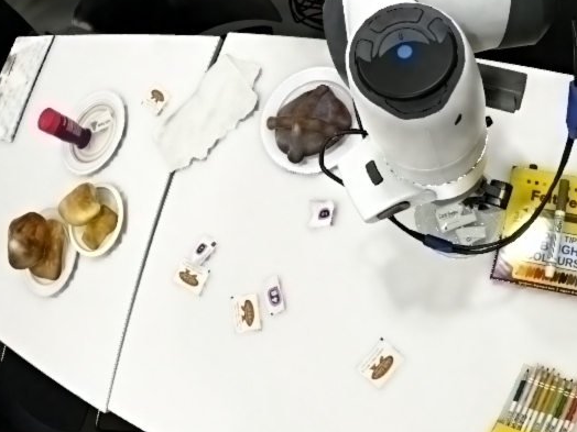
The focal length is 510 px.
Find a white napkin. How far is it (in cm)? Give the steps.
Position in the image: (191, 134)
Edge pixels: (164, 156), (255, 64)
Span in the image = √((255 - 164)² + (156 - 64)²) = 129 px
Physical span ≈ 23.8 cm
Distance = focal length × physical span / span in the image = 510 × 23.8 / 129 = 94.1 cm
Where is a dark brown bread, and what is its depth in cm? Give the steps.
Position in the image: (297, 119)
Edge pixels: (277, 147), (340, 100)
Span in the image = √((340 - 277)² + (147 - 100)²) = 79 px
Physical span ≈ 12.6 cm
Distance = focal length × physical span / span in the image = 510 × 12.6 / 79 = 81.3 cm
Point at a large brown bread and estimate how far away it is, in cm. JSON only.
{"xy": [30, 233], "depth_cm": 85.9}
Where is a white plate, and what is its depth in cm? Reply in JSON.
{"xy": [78, 164], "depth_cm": 95.9}
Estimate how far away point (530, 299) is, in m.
0.658
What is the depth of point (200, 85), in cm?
91.2
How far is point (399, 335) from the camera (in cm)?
69.8
